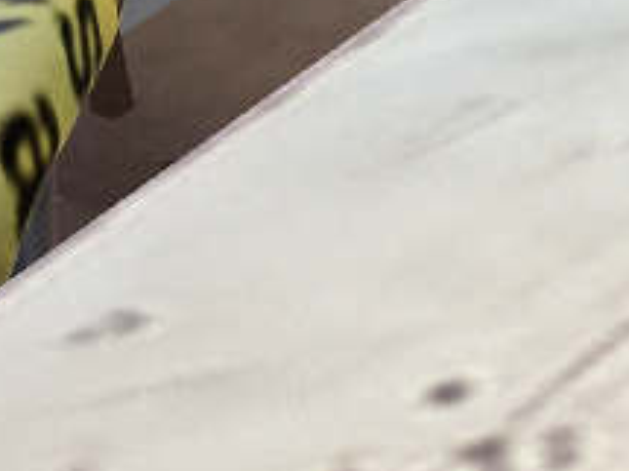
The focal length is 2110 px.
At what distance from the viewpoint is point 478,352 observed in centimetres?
19.9

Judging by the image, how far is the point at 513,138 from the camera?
0.758ft

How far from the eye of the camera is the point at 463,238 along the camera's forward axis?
0.216 meters

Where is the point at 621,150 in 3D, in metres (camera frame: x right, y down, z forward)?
(0.033, -0.009, 0.226)

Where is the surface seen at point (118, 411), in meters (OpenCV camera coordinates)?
(-0.018, 0.016, 0.199)

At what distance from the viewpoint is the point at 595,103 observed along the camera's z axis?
235 millimetres

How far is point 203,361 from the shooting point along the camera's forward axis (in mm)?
204

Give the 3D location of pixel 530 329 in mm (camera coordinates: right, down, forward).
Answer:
(21, 9, 201)

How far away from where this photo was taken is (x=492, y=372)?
0.644ft

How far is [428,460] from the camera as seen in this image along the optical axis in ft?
0.613

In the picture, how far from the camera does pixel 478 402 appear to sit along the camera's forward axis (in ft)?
0.633

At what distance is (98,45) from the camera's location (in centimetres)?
43.9
